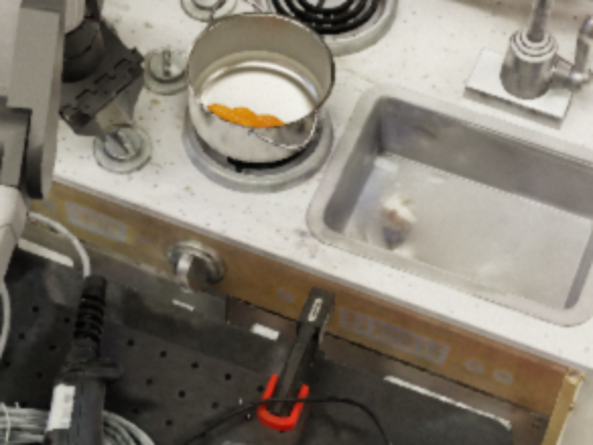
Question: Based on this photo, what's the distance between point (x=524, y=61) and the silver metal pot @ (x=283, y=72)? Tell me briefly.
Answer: About 0.21 m.

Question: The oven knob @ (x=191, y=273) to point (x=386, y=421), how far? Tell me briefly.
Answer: Somewhere around 0.33 m.

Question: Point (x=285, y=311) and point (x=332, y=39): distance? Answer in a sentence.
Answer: It's about 0.25 m.

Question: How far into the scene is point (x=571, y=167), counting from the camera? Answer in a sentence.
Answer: It's about 1.69 m away.

